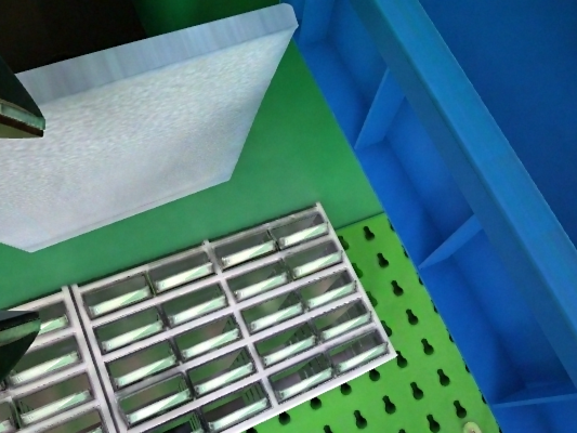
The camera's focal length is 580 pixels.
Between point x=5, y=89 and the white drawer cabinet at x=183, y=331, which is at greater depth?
I think the white drawer cabinet at x=183, y=331.

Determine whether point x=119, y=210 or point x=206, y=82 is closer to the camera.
Point x=206, y=82, it seems.

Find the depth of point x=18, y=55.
It's roughly 26.6 cm from the lens.

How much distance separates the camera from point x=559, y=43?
I'd say 37.7 cm.

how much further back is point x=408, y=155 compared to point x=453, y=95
Approximately 8.0 cm.

